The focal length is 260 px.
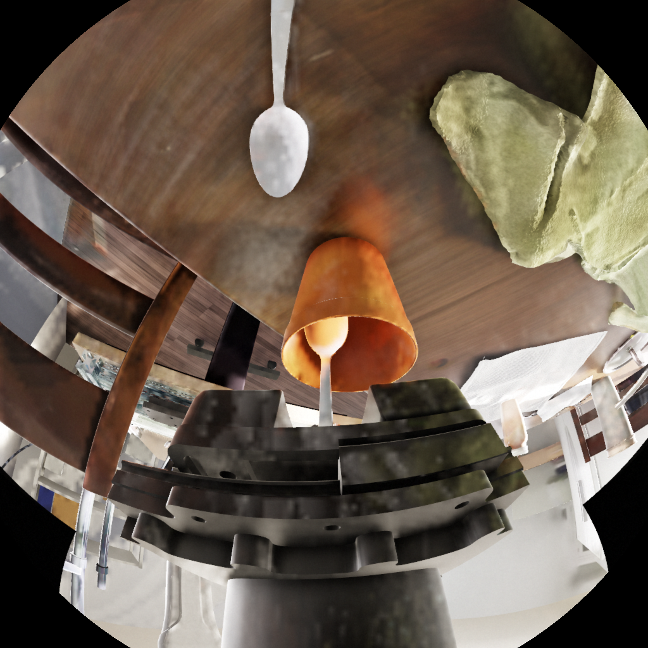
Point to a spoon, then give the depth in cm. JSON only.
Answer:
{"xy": [275, 170], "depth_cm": 13.3}

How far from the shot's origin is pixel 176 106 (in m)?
0.101

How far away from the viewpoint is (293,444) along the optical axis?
0.124ft

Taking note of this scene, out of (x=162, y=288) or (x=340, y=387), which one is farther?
(x=162, y=288)

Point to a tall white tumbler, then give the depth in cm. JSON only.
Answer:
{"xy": [602, 390], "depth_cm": 35.8}

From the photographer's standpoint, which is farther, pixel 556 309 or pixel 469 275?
pixel 556 309

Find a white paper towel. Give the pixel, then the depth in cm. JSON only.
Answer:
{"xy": [555, 366], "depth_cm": 28.2}

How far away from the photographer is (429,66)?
0.275 ft

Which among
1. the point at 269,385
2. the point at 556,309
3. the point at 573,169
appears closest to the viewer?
the point at 573,169

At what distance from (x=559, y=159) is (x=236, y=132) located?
18.7 centimetres

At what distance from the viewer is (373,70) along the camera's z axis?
0.091 meters

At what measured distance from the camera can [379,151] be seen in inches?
5.09

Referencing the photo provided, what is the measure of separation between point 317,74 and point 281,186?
0.071 metres

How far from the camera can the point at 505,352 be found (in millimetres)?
280

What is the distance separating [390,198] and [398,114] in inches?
2.22

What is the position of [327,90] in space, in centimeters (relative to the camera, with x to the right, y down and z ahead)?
(0.2, -12.8, 10.2)

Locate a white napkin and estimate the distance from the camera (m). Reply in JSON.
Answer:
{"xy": [548, 409], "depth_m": 0.449}

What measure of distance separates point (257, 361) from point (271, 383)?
30.8 cm

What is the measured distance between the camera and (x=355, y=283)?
133 millimetres

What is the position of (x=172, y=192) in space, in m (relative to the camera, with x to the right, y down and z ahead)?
(-0.108, -0.094, 0.147)

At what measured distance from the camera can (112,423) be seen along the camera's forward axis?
0.144m
